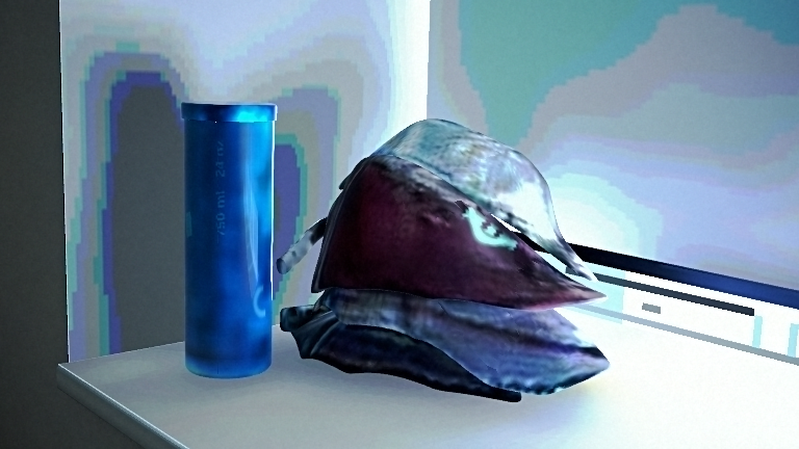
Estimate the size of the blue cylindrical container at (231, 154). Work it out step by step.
True size: about 22.0 cm
Edges: (228, 101), (228, 379)
Size in the image = 379 - 101 = 278 px
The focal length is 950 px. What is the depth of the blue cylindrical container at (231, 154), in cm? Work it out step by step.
Distance = focal length * true size / size in the image = 950 * 22.0 / 278 = 75.2 cm
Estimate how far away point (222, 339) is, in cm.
74.9
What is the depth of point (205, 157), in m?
0.728
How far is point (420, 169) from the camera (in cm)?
74.3
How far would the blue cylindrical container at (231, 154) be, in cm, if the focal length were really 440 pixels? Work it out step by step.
Distance = focal length * true size / size in the image = 440 * 22.0 / 278 = 34.8 cm
